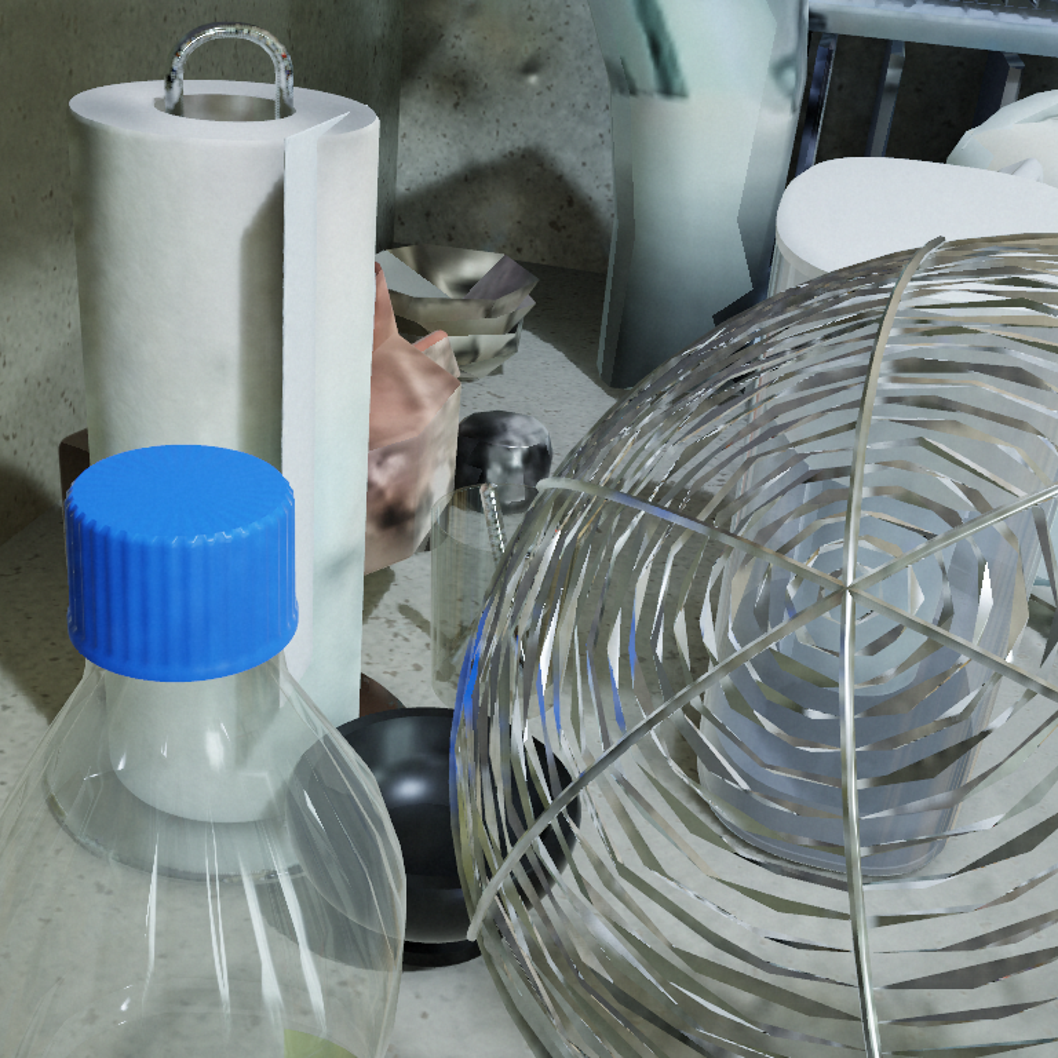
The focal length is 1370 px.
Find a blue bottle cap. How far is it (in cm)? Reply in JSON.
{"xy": [225, 580], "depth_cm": 21.3}
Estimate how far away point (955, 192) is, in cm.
55.9
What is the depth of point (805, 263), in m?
0.474
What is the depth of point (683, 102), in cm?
88.3
